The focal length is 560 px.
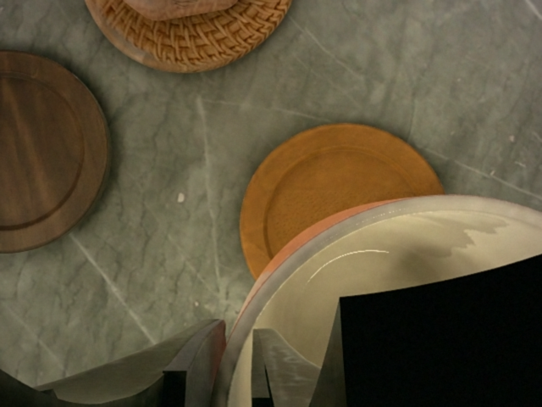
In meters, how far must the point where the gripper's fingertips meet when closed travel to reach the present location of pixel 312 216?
0.132

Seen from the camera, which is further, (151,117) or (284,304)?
(151,117)

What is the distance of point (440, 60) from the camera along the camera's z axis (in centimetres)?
25.6

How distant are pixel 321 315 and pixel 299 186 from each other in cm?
7.4

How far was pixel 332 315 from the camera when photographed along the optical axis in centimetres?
18.7

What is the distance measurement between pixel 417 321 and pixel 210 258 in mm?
237

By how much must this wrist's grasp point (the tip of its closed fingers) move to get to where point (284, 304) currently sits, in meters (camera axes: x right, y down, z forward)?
(0.011, 0.010, 0.068)

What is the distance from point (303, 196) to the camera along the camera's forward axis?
246mm

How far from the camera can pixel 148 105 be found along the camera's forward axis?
255 mm

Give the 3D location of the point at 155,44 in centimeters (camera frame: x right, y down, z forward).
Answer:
(-5.2, -7.1, 24.9)

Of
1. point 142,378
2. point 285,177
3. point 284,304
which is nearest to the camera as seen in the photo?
point 142,378

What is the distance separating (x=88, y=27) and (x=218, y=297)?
0.449 ft

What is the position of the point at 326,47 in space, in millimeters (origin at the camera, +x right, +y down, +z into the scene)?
(25, -72, 256)

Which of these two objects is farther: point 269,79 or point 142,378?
point 269,79

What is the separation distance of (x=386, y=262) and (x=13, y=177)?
16.7 cm

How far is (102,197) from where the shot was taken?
25.3 cm

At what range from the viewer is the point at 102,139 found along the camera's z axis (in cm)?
24.6

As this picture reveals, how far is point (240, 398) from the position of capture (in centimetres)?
12.5

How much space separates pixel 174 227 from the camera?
0.253m

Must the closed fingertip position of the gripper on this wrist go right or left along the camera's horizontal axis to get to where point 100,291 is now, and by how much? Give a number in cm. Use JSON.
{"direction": "left", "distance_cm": 7.1}

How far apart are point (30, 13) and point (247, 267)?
0.153 metres

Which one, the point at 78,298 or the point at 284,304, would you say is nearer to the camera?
the point at 284,304

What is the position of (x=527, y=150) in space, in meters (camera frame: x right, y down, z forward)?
(0.117, -0.024, 0.255)

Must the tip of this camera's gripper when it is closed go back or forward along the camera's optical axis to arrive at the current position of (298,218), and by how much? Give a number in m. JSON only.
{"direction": "forward", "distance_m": 0.128}

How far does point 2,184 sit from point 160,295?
85 mm

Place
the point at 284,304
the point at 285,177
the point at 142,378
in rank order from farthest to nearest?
the point at 285,177 > the point at 284,304 > the point at 142,378

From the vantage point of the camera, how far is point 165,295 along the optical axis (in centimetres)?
25.2
